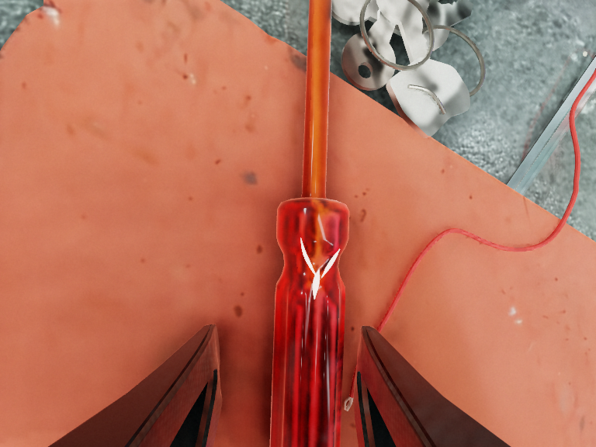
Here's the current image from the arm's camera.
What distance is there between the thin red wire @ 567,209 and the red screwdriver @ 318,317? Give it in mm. 109 millimeters.
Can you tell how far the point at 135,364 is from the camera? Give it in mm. 98 millimeters.
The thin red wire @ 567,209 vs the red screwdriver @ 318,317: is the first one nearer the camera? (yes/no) No.
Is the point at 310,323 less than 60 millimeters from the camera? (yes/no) No.
